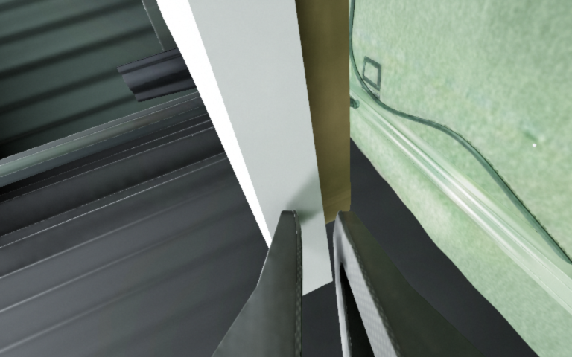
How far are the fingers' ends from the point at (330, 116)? Estimated at 3.6 centimetres.
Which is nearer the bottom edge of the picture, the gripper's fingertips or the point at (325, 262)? The point at (325, 262) is nearer the bottom of the picture than the gripper's fingertips.
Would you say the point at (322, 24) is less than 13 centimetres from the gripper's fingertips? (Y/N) Y
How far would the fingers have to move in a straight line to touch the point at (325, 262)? The gap is 3.3 centimetres.
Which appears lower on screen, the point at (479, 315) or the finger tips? The point at (479, 315) is lower in the picture.
